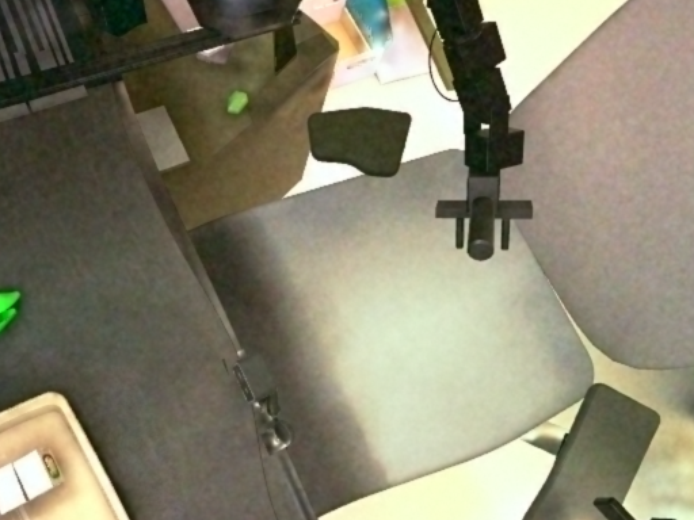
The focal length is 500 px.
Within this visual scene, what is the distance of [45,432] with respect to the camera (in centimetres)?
49.1

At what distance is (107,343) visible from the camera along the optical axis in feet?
1.735

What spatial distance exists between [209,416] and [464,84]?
425 mm

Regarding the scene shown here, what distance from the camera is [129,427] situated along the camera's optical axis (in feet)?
1.676

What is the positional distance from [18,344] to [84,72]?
32.7 centimetres

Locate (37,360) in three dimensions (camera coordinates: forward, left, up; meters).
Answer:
(0.509, 0.321, -0.104)

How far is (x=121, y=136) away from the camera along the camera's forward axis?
597 mm

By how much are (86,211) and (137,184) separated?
0.213ft

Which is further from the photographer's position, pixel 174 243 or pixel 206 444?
pixel 174 243

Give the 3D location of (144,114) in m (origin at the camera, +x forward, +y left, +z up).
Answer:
(0.803, 0.332, 0.239)

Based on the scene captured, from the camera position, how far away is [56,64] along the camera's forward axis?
60.6cm

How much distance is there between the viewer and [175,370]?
0.536m

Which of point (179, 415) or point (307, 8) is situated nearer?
point (179, 415)

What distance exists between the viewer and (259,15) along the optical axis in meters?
0.657

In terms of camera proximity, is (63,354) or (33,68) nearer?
(63,354)

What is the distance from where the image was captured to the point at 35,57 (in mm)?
603

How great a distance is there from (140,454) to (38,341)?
159mm
